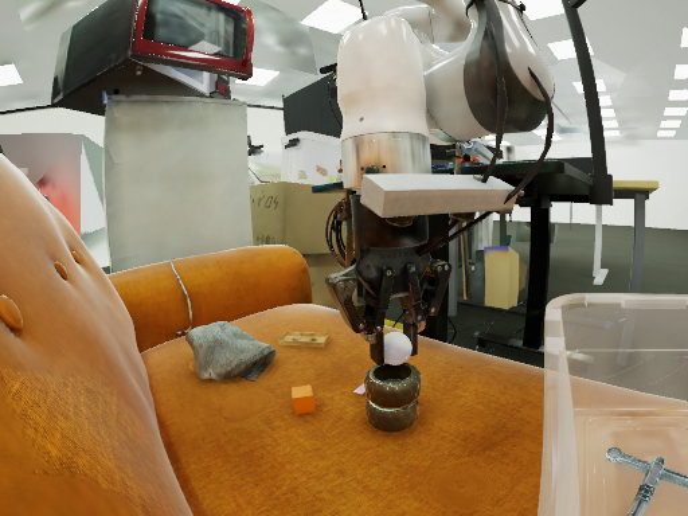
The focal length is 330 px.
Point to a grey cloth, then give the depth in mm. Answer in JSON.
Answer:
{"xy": [230, 352], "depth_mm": 453}

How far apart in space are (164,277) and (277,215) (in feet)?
2.921

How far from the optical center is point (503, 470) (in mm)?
232

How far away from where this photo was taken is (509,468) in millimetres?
233

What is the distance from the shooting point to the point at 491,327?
1685 millimetres

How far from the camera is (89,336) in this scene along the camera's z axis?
8.11 inches

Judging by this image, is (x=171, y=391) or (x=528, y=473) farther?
(x=171, y=391)

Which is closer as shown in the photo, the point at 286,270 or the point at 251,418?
the point at 251,418

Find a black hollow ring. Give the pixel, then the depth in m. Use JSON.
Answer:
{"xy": [390, 378], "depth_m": 0.362}

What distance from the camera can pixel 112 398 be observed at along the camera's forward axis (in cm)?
17.1

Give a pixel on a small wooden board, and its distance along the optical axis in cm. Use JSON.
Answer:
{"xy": [285, 339], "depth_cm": 59.6}

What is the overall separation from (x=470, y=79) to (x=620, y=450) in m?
0.363

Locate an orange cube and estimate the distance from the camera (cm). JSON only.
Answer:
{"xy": [304, 403], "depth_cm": 36.9}

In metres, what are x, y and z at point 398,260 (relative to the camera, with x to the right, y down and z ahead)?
(0.053, 0.002, 0.318)

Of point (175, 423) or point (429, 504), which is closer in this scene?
point (429, 504)

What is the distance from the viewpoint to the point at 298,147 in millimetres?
1612

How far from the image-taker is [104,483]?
0.270 feet

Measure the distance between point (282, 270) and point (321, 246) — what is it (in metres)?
0.798

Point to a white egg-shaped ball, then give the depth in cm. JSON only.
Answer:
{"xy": [401, 350], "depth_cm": 32.6}

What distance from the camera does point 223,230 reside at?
3.187ft

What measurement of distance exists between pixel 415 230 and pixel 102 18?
0.988m

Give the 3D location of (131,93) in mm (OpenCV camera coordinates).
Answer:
(-632, -489, 744)
